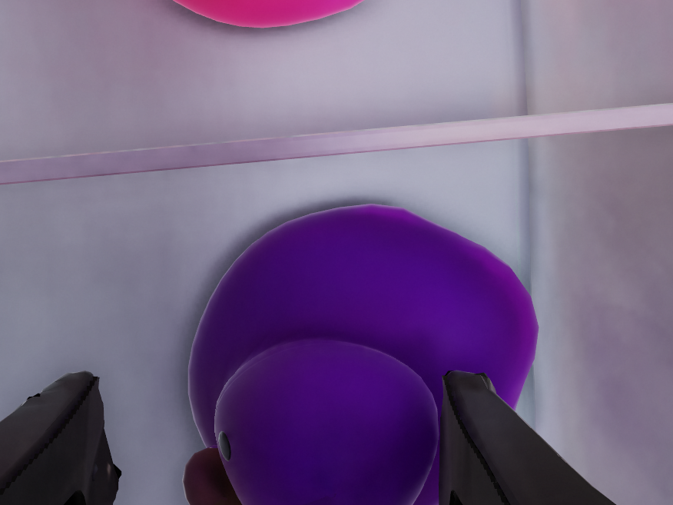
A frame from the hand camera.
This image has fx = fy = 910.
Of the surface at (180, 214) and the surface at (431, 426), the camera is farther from the surface at (180, 214).
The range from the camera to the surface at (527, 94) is 15.0 cm.
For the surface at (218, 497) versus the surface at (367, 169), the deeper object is the surface at (367, 169).
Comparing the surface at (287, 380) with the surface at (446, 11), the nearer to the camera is the surface at (287, 380).
